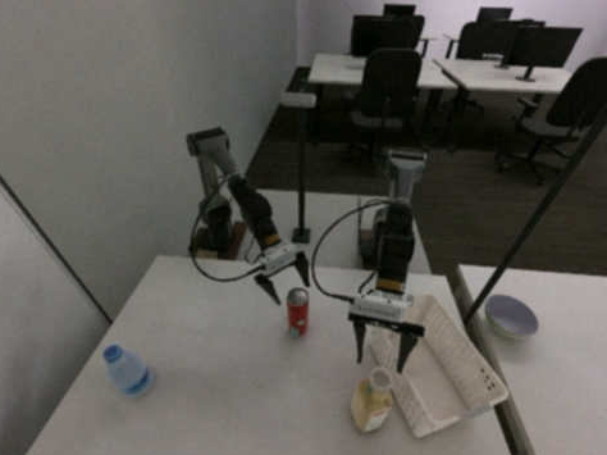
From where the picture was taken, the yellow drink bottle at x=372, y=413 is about 55.6 cm away.
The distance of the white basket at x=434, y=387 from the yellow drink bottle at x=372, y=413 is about 23.9 cm.
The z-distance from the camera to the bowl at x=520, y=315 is 82.1 cm.
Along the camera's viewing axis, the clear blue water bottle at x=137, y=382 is 65.6 cm out.
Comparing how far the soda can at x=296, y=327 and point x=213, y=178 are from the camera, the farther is point x=213, y=178.
